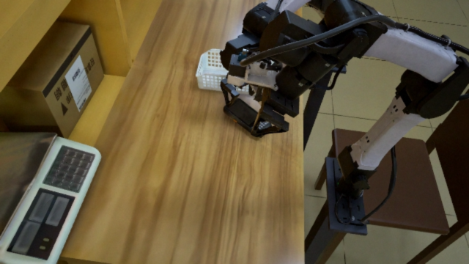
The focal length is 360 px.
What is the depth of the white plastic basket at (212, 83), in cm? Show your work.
Physical span ~ 14.0 cm
Edge pixels: (208, 89), (218, 49)
Apparent span = sqrt((218 - 208)**2 + (89 - 49)**2) = 41 px
Distance = focal length * physical span / apparent span = 360 * 14.0 / 41 = 122.9 cm
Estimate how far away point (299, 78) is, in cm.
61.2
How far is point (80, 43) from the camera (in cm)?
107.2
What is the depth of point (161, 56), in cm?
128.2
